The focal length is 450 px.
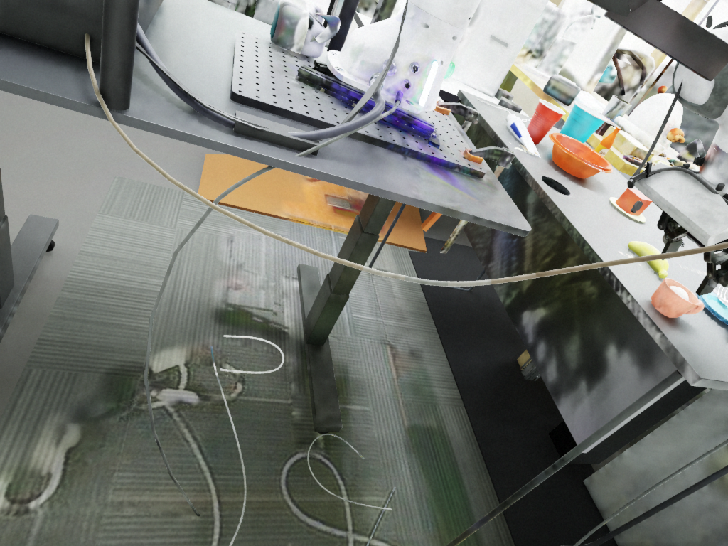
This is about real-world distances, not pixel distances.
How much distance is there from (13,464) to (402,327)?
1110mm

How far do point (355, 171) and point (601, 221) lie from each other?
23.49 inches

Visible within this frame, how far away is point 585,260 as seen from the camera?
2.716 ft

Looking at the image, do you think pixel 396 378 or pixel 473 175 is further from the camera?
pixel 396 378

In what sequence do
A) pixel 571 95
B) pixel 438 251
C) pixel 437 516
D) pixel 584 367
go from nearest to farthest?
pixel 584 367 < pixel 437 516 < pixel 571 95 < pixel 438 251

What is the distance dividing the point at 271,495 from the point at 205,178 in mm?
1252

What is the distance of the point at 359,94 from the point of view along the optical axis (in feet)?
2.588

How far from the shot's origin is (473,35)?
70.15 inches

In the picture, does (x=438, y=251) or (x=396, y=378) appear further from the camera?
(x=438, y=251)

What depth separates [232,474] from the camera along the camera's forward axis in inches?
39.74

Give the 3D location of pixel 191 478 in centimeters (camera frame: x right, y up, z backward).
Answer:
(-37.0, -44.1, -97.0)

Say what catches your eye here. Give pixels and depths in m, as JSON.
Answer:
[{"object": "red plastic cup", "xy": [551, 114], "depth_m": 1.158}, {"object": "teal plastic cup", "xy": [589, 119], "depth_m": 1.204}]

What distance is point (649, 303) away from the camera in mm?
727

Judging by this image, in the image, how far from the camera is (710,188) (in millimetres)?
540

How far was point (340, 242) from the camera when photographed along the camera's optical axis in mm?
1859

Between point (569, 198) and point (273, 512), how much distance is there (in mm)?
936

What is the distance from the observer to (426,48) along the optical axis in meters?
0.755

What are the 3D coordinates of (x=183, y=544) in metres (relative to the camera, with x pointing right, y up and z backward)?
(-0.349, -0.527, -0.877)
